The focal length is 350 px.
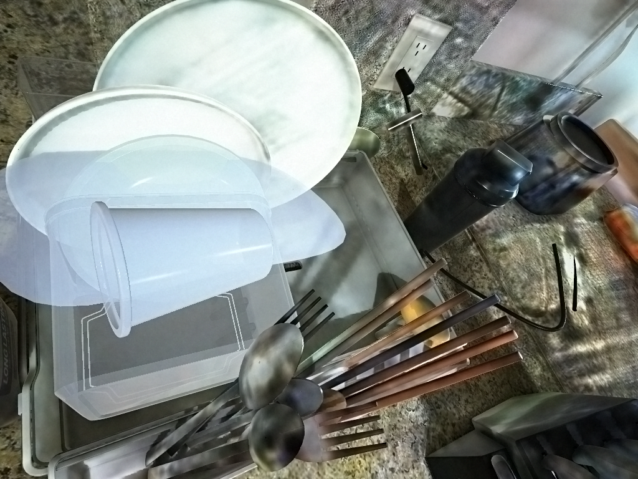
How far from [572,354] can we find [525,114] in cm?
54.2

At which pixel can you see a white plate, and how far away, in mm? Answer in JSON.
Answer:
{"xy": [134, 110], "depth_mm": 253}

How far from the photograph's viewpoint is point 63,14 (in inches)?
13.21

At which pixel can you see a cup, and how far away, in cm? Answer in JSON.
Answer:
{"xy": [169, 261], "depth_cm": 18.2}

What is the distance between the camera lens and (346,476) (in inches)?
15.17

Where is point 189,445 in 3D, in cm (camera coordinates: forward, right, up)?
(29.8, -11.2, -17.8)

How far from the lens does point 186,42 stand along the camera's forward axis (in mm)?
273

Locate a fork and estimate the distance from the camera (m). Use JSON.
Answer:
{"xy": [309, 443], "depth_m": 0.215}

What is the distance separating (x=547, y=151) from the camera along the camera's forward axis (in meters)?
0.574

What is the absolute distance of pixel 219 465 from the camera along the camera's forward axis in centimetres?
26.8

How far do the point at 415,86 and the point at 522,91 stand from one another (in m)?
0.272

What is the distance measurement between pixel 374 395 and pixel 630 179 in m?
0.977

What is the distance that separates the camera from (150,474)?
0.906 ft

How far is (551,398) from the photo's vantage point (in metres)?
0.420

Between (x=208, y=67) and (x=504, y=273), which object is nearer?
(x=208, y=67)

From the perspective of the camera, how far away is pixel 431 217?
1.704ft

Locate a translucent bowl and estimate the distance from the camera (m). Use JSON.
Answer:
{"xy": [155, 150], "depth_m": 0.273}

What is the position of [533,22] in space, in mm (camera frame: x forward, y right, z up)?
(565, 351, 355)

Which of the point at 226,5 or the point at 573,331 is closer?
the point at 226,5

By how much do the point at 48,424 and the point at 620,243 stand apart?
0.905 metres

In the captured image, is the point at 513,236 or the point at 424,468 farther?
the point at 513,236

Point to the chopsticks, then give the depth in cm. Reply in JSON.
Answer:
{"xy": [447, 378], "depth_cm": 20.9}

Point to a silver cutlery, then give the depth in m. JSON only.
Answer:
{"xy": [274, 352], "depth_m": 0.196}
